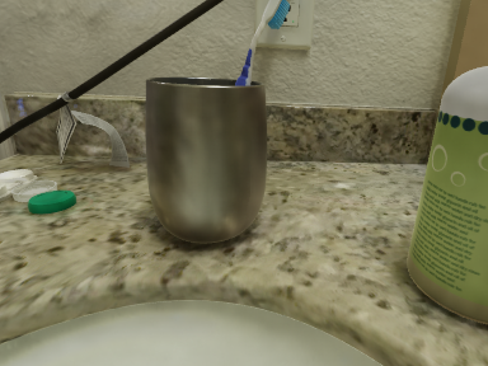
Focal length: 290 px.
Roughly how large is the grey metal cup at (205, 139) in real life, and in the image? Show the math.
Actual size ≈ 12.9 cm
Edge pixels: (205, 77), (205, 242)
Size in pixels = 242 - 77 = 165 px
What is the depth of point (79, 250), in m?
0.193
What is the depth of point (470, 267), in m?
0.144
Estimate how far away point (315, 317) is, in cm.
16.2
